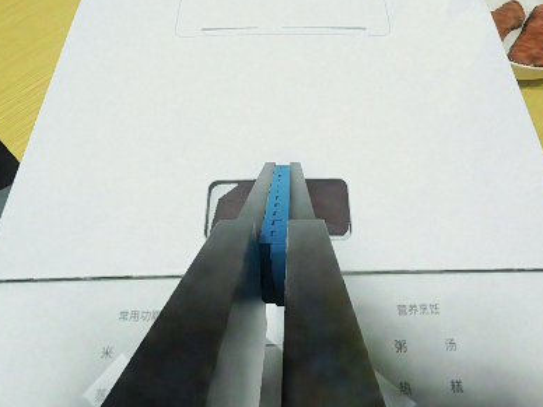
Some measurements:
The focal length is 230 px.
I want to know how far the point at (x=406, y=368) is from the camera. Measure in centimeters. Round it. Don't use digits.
seven centimetres
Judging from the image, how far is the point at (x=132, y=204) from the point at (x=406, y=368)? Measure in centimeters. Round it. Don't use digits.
twelve centimetres
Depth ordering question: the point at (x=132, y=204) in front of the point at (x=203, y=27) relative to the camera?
yes
